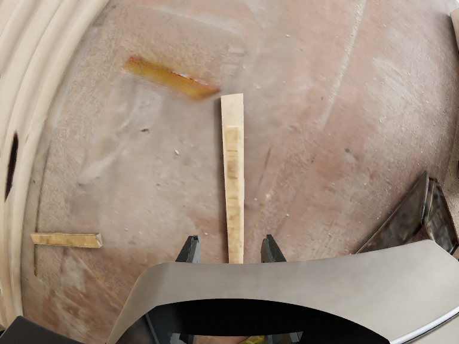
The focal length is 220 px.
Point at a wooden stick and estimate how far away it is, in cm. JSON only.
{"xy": [229, 114], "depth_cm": 15.9}
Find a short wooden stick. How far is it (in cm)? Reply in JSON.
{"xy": [94, 242], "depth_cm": 16.7}
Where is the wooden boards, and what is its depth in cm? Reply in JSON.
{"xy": [54, 22], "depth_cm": 12.2}
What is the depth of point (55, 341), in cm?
1.5
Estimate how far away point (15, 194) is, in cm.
15.2
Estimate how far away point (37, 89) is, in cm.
14.1
